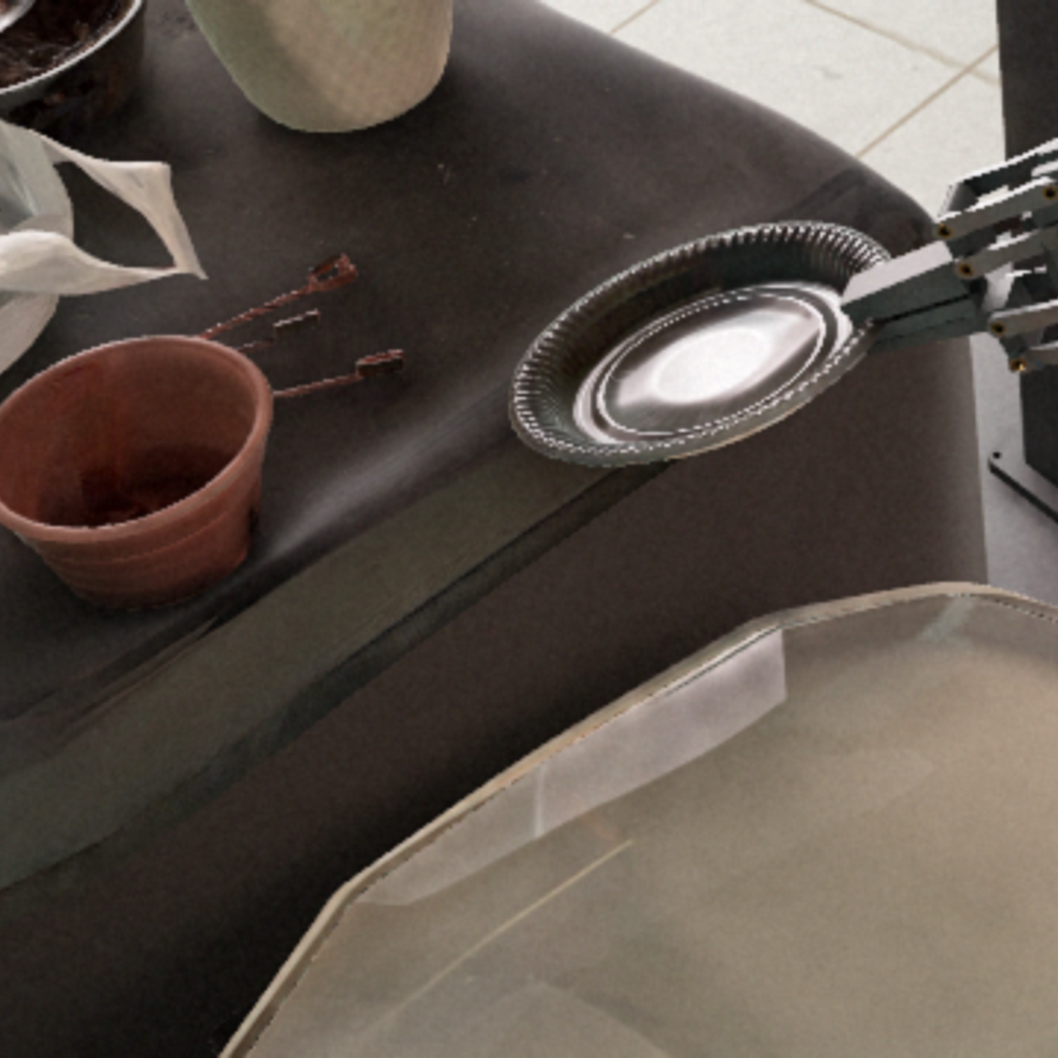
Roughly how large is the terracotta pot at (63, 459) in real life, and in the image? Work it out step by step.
Actual size ≈ 12.6 cm
Opposite edges: (44, 561), (246, 359)
Size in the image = √((246 - 44)² + (561 - 359)²) = 286 px
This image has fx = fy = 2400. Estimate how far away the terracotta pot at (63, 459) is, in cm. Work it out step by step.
Depth = focal length · actual size / size in the image = 2400 · 12.6 / 286 = 105.7 cm
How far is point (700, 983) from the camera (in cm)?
95.0
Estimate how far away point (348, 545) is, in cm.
104.0
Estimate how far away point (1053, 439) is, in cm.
172.7
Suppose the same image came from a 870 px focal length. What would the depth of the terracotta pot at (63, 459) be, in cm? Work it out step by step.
Depth = focal length · actual size / size in the image = 870 · 12.6 / 286 = 38.3 cm
